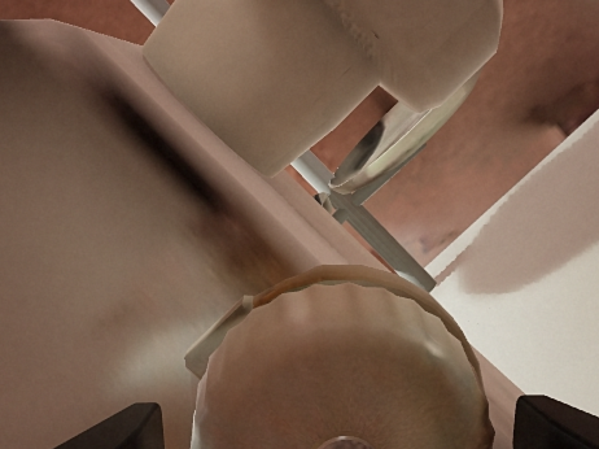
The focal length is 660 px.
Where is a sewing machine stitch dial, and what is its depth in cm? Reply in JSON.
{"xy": [294, 443], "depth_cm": 9.6}
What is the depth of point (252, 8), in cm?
12.4
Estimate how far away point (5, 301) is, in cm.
11.5
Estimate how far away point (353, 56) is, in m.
0.13
